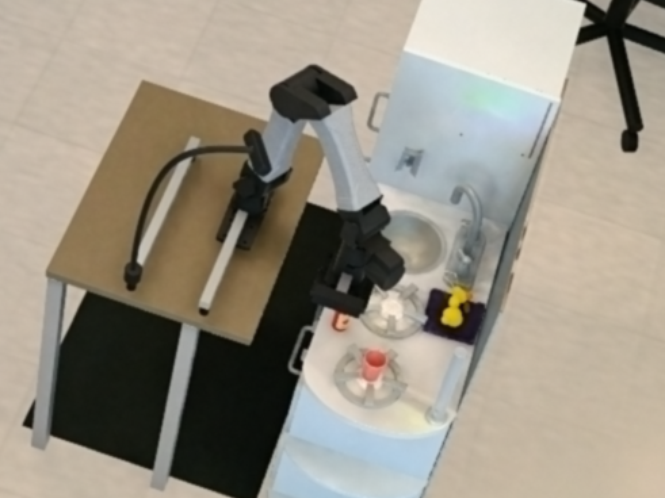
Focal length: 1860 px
The distance of pixel [507, 286] from the red cup @ [377, 356] is about 1 ft.
The range from the camera to pixel [389, 187] is 12 ft.
In camera coordinates, the spout @ [476, 203] has a depth of 12 ft.
Seen from the camera, of the red cup @ [377, 356] and pixel [229, 370] the further one is pixel [229, 370].
Pixel [251, 226] sits 11 ft from the camera.
The camera sees pixel [251, 405] at a depth of 13 ft.
Pixel [102, 437] sits 13 ft from the camera.
